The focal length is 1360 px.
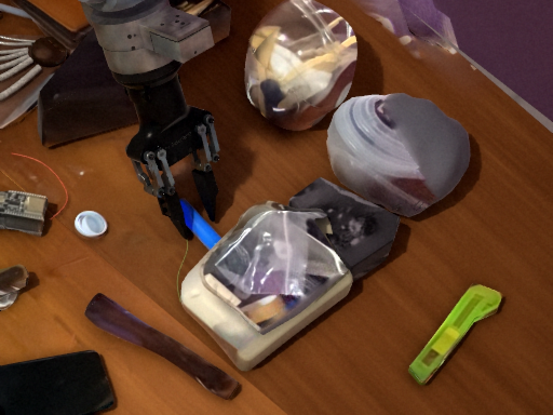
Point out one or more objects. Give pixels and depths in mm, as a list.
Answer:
- dark elongated handle (108, 310): 1292 mm
- circuit board (28, 206): 1366 mm
- cream tray (250, 278): 1325 mm
- white bottle cap (93, 227): 1386 mm
- green utility knife (468, 305): 1387 mm

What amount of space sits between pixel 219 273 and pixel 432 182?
0.252 metres

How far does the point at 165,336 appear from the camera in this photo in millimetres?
1310

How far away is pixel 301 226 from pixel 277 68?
9.01 inches

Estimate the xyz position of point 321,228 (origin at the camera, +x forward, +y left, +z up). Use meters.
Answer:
(1.385, -0.046, -0.021)

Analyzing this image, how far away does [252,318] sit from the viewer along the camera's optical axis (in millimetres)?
1308

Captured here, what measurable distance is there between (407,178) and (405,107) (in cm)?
7.8

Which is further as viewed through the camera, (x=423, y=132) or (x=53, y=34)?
(x=53, y=34)

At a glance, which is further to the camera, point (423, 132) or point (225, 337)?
point (423, 132)

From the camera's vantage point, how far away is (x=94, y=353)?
128.8cm

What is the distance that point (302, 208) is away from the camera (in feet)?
4.613

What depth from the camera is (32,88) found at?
1479mm

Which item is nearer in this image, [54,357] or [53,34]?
[54,357]

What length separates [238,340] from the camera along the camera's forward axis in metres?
1.305

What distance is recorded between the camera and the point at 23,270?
131.3 centimetres

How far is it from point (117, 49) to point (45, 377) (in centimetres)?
31.2

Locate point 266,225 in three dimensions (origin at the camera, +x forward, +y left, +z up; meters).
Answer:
(1.320, 0.010, -0.017)

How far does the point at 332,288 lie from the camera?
1350 mm
